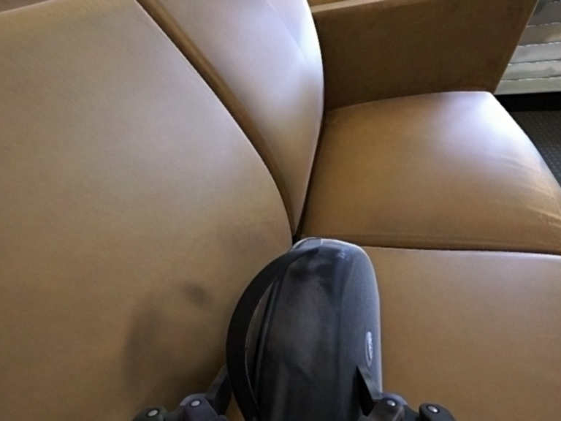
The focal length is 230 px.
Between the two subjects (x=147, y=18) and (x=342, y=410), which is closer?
(x=342, y=410)

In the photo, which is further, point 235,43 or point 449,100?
point 449,100

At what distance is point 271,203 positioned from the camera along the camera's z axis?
1.158 ft

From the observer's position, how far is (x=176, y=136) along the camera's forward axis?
0.23m

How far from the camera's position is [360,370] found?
5.80 inches

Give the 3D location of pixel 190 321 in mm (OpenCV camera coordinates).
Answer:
(-74, 93, 200)

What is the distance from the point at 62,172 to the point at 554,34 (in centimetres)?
168.7

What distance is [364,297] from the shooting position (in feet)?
0.68

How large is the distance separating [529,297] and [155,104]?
523mm

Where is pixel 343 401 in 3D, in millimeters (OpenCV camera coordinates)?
(38, 110, 130)

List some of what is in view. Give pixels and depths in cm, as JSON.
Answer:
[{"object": "dark zip case", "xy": [287, 365], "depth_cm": 13.9}]

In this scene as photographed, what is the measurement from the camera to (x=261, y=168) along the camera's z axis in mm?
342

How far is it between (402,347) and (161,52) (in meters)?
0.46

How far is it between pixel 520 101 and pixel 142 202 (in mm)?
1902

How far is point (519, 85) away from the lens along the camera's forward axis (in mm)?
1057

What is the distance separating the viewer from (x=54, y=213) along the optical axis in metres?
0.14

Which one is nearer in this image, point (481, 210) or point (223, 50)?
point (223, 50)

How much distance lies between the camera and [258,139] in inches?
13.42
